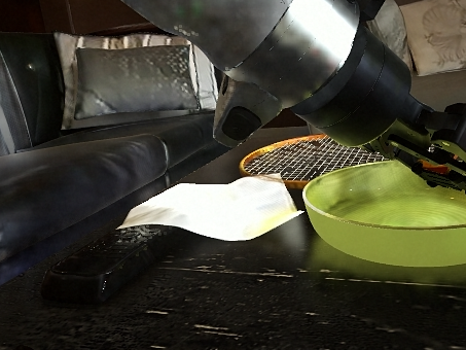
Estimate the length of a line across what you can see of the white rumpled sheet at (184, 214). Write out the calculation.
Physical size ≈ 17.2 cm
Edges: (122, 223), (293, 201)
Size in pixels = √((293 − 122)² + (223 − 201)²) = 172 px
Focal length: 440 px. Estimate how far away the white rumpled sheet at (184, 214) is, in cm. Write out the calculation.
Depth = focal length × physical size ÷ size in pixels = 440 × 17.2 ÷ 172 = 44.0 cm
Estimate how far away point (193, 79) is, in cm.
170.7
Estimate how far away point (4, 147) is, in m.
1.460
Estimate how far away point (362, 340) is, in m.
0.240
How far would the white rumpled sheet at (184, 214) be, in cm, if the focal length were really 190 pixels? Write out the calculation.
Depth = focal length × physical size ÷ size in pixels = 190 × 17.2 ÷ 172 = 19.0 cm
